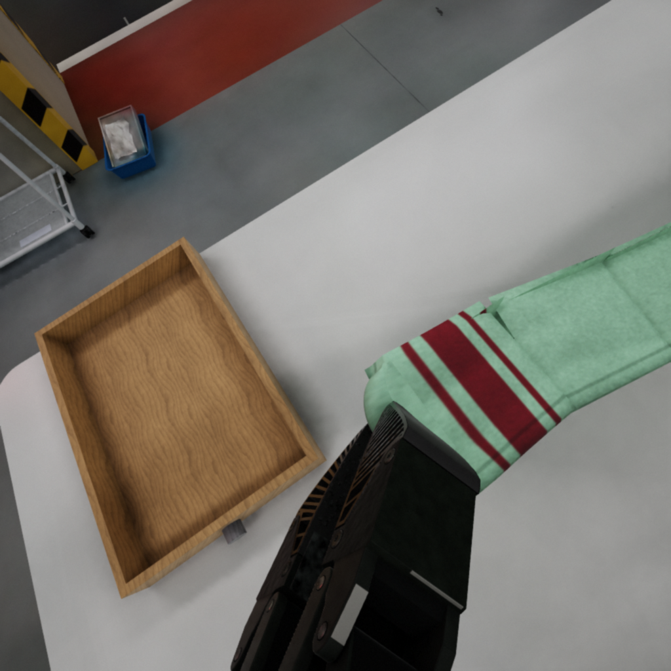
From where this photo was taken, how far away is the wooden container at <149, 338> in cm? 44.4
Give an estimate of the distance between the rack at <38, 221> and the spot at <70, 566>. I need it in cm. 172.8
Camera distance of the rack at <38, 221> in cm? 160.0
dist the wooden container at <149, 338> to the spot at <62, 389> in cm? 9.9
distance camera the spot at <310, 99>
I need it in cm. 170.8
Which of these two is further from the camera: the spot at <329, 144>, the spot at <62, 389>? spot at <329, 144>
